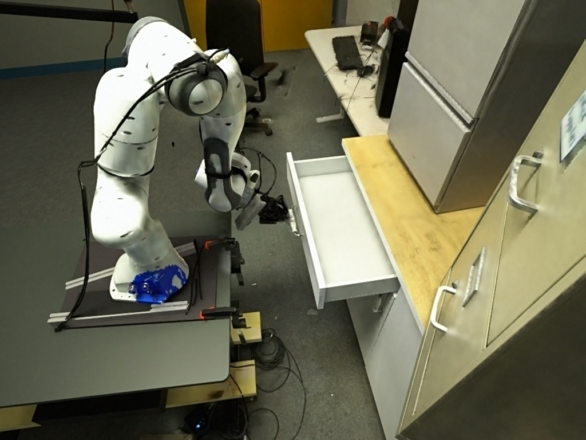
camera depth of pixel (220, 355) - 927 mm
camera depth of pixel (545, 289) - 289 mm
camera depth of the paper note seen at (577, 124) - 340 mm
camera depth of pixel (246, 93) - 2423 mm
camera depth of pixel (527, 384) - 361 mm
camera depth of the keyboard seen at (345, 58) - 2184 mm
